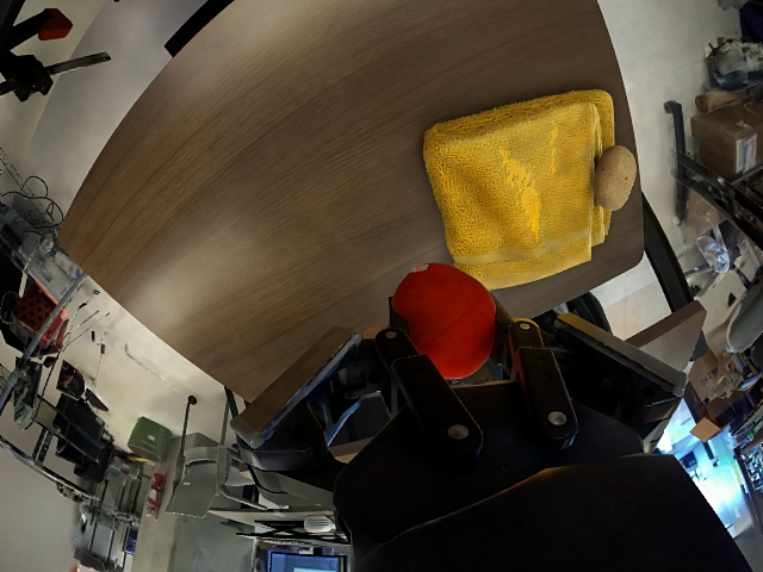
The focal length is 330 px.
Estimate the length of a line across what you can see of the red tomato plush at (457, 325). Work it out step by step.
Real span ~ 5.1 cm
Endpoints: (407, 275), (488, 356)
Span in the image = sqrt((488 - 407)**2 + (356 - 275)**2) = 115 px
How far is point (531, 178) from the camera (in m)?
0.251
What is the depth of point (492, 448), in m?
0.070
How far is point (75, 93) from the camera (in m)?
0.665
